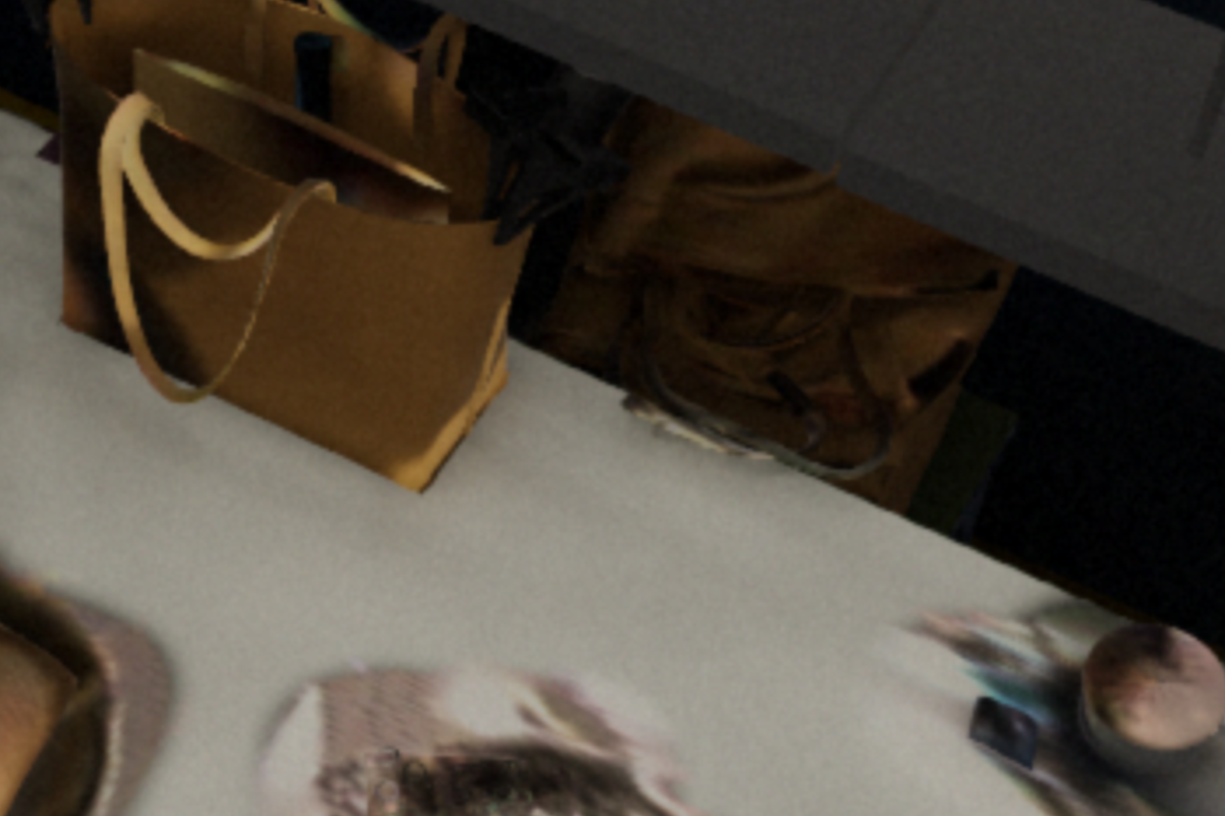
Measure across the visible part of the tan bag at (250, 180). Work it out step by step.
Actual size ≈ 37.8 cm
Edge pixels: (59, 110), (517, 279)
Apparent size = √((517 - 59)² + (279 - 110)²) = 488 px
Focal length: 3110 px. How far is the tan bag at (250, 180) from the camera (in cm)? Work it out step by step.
Depth = focal length · actual size / apparent size = 3110 · 37.8 / 488 = 240.9 cm
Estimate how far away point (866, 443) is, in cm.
265.9
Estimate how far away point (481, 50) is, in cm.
319.4
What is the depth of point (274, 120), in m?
2.360
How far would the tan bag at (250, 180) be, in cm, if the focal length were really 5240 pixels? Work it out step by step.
Depth = focal length · actual size / apparent size = 5240 · 37.8 / 488 = 405.9 cm
